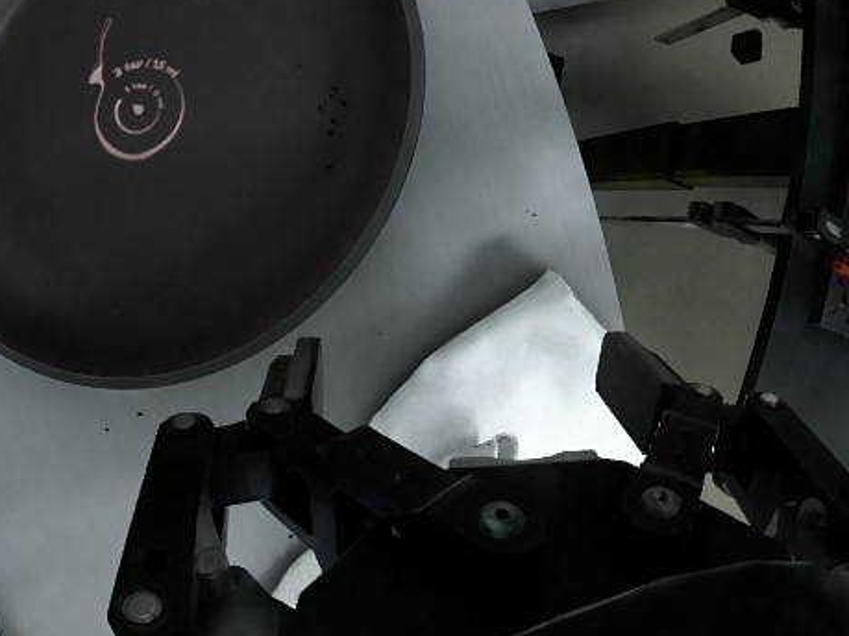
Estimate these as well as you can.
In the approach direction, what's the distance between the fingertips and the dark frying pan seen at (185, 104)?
15.9 cm.
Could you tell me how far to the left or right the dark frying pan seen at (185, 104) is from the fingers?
Left: 12.9 cm.
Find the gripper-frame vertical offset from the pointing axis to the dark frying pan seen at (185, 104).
Up: 8.1 cm.
